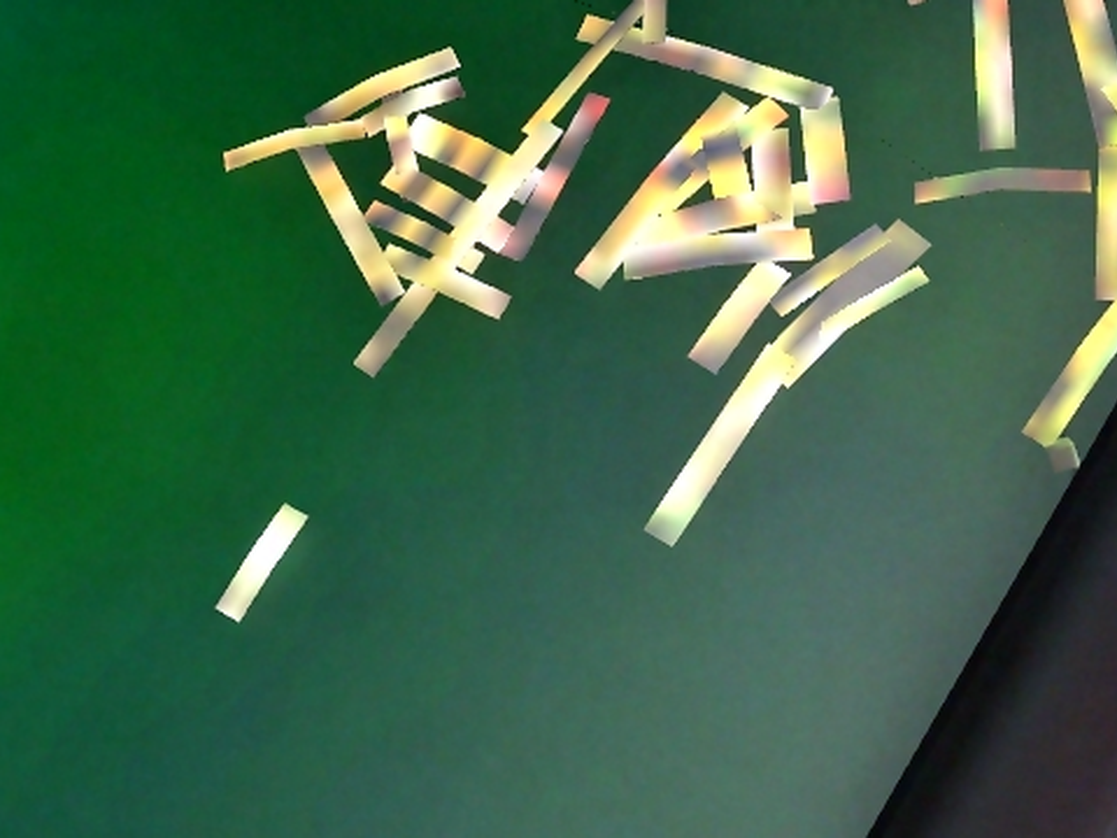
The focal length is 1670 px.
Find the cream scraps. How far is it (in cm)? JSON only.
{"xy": [676, 178], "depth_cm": 16.5}
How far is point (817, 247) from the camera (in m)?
0.164
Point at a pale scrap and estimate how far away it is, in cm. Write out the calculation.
Position in the image: (233, 608)
Endpoints: (227, 614), (296, 509)
Apparent size = √((296 - 227)² + (614 - 509)²) = 126 px
Actual size ≈ 1.2 cm
Distance from the camera = focal length · actual size / apparent size = 1670 · 1.2 / 126 = 15.9 cm
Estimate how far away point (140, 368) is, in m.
0.168
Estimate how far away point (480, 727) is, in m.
0.150
